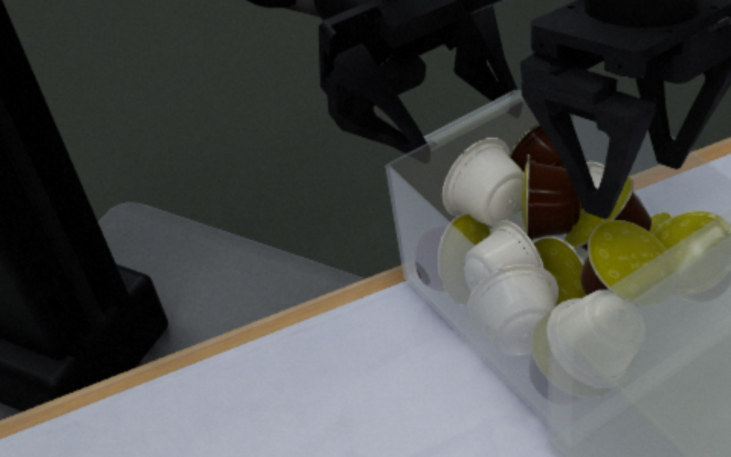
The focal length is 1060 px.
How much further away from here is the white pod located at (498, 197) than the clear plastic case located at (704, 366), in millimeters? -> 149
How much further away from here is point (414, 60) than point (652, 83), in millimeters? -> 147
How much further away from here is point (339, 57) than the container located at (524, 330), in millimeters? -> 92
